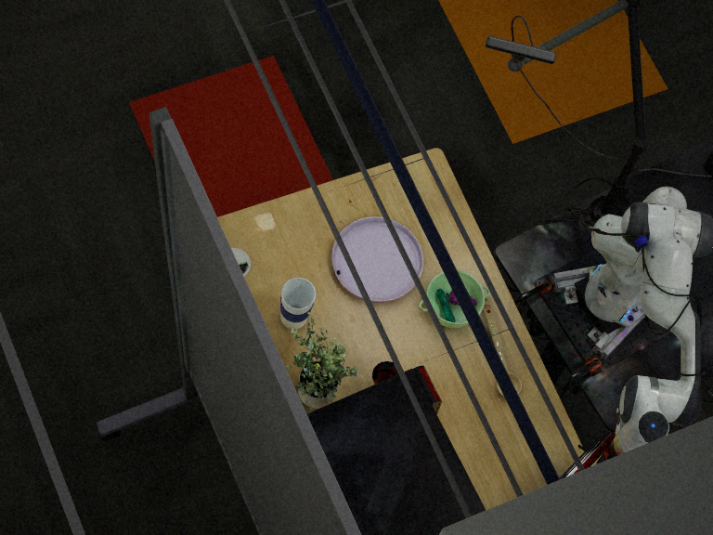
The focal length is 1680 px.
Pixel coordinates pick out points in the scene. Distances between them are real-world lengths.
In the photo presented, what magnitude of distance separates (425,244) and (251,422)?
2.879 ft

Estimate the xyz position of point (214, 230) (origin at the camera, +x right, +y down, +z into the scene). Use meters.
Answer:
(-0.282, -0.073, 3.347)

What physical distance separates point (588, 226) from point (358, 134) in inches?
63.87

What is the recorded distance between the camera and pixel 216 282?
3.57 m

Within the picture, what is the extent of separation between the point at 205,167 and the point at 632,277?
5.619 ft

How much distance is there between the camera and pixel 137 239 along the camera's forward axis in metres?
5.35

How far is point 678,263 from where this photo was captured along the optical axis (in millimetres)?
3780

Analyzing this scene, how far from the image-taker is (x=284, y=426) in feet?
11.18

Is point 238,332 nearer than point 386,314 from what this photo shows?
Yes

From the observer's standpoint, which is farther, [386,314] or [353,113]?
[353,113]

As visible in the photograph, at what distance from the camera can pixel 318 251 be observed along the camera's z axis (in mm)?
4493

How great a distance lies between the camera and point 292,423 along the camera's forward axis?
3.28m

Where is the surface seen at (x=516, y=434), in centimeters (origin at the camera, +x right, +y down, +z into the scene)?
(41.3, 43.0, 434.2)

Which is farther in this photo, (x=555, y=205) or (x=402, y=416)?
(x=555, y=205)

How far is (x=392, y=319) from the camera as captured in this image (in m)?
4.44

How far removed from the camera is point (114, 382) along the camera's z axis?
5.15 meters

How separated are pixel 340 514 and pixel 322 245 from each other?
1.46 meters
